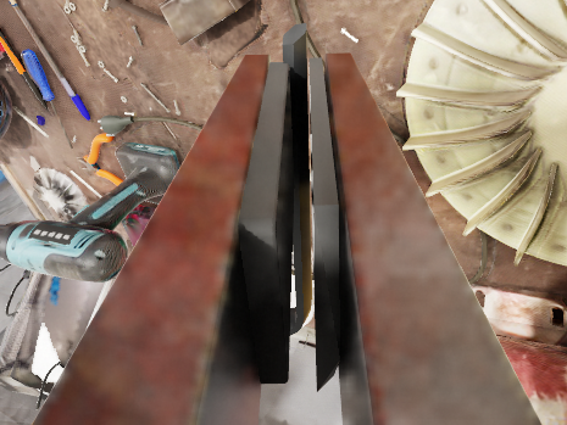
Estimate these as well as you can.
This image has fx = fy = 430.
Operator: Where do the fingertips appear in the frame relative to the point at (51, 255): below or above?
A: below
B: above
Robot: B
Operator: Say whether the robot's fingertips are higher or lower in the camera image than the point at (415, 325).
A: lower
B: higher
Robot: B
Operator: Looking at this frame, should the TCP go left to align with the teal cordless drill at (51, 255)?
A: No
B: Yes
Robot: B
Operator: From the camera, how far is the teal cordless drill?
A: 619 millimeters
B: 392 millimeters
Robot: B
